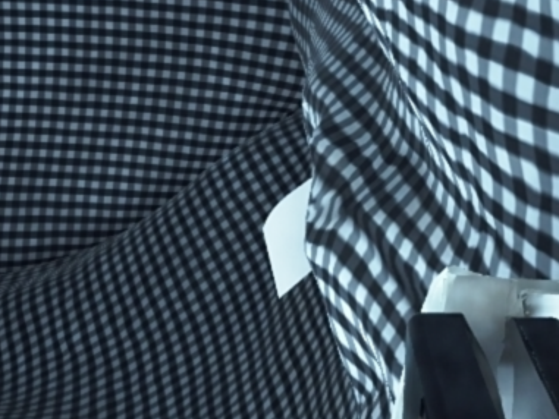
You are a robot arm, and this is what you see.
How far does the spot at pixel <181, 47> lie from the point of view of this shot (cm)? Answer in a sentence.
I'd say 61.7 centimetres.
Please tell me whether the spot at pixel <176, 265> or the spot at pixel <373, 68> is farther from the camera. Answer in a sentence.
The spot at pixel <176, 265> lies farther out.
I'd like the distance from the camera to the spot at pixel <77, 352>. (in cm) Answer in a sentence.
Its depth is about 53.1 centimetres.
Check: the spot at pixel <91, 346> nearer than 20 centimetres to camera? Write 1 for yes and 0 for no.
0
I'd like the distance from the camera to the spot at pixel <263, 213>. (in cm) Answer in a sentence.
It's 52.0 centimetres away.
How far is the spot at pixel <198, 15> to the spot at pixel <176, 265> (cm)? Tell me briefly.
Estimated: 14.2 centimetres.
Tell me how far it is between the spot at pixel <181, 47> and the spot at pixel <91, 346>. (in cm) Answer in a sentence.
The distance is about 16.6 centimetres.
